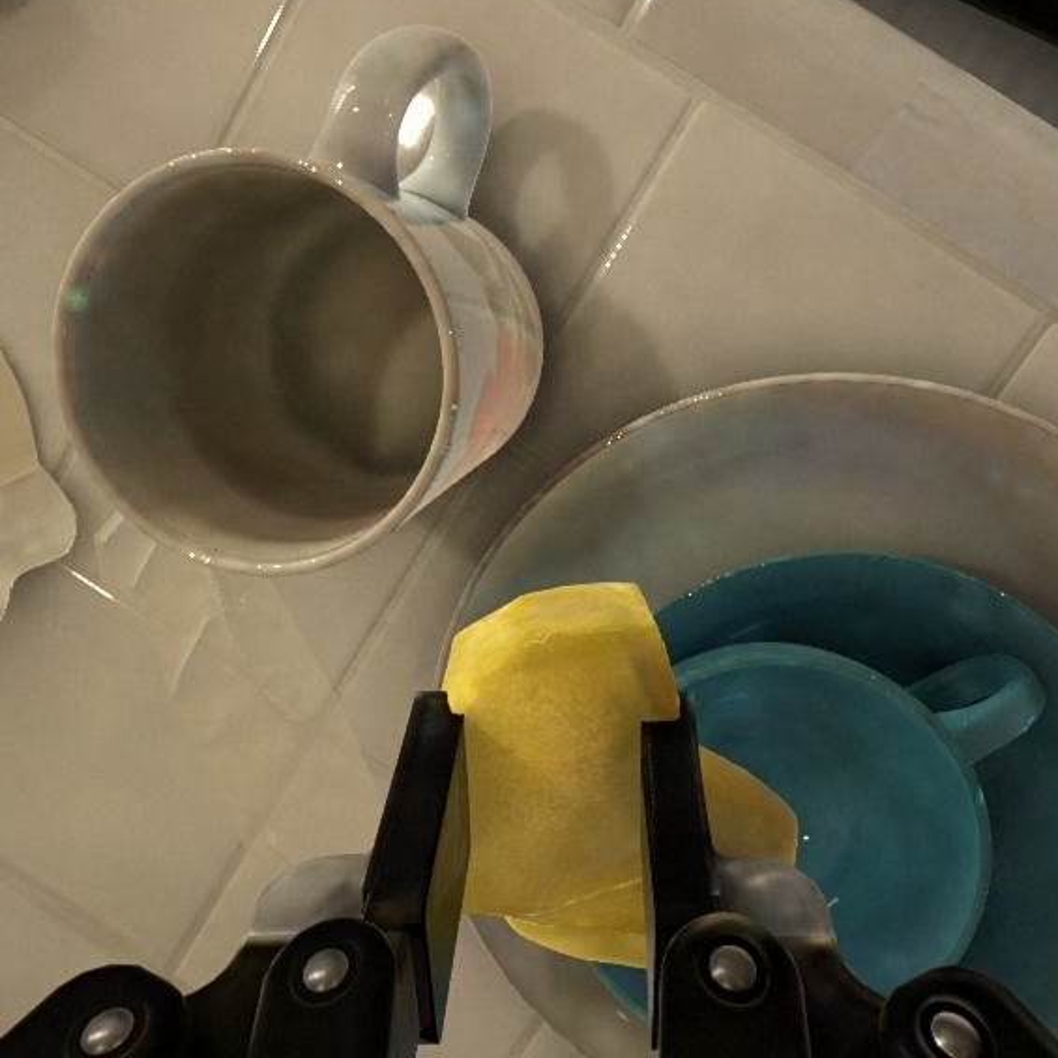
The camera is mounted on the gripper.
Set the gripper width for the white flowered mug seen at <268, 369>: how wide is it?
~10.6 centimeters
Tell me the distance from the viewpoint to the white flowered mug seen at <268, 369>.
~27.4 centimeters
